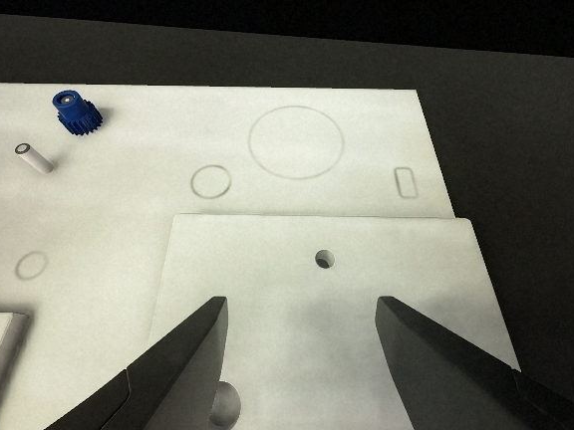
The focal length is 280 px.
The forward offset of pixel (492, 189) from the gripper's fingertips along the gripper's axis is 95 mm.
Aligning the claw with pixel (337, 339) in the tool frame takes 17 mm right and 29 mm down.
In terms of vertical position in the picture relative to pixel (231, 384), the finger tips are further up.
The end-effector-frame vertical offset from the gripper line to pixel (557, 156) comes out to 35 mm up.
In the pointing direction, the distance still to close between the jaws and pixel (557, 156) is 114 mm.
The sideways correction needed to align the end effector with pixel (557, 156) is 179 mm right.
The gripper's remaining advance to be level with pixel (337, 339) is 20 mm.
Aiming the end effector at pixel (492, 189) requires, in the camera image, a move up.
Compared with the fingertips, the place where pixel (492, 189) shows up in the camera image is higher.
